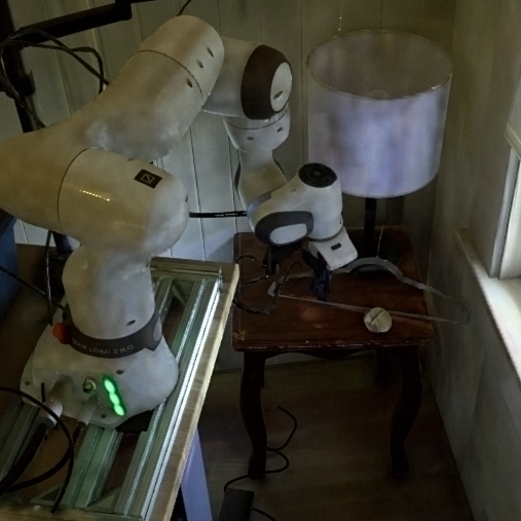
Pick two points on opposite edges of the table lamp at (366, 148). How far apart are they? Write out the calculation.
Real size ≈ 25.9 cm
Endpoints: (308, 149), (441, 147)
Size in the image = √((441 - 308)² + (149 - 147)²) = 133 px
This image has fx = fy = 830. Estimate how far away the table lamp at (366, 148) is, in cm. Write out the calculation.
Distance from the camera = focal length × real size / size in the image = 830 × 25.9 / 133 = 161.6 cm
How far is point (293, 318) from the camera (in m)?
1.753
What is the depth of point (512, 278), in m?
1.569
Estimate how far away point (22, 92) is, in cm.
119.9
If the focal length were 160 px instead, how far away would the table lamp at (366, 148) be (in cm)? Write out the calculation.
Distance from the camera = focal length × real size / size in the image = 160 × 25.9 / 133 = 31.2 cm
